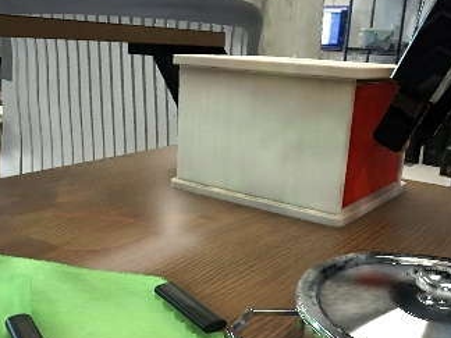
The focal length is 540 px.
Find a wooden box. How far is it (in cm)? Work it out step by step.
Pixel: (265, 123)
Opposite edges: (285, 215), (293, 58)
Apparent size = √((293 − 285)² + (215 − 58)²) = 157 px
True size ≈ 10.9 cm
Depth = focal length × true size / apparent size = 540 × 10.9 / 157 = 37.5 cm
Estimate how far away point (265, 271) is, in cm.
29.3
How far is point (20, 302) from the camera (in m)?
0.222
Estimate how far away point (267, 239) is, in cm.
34.2
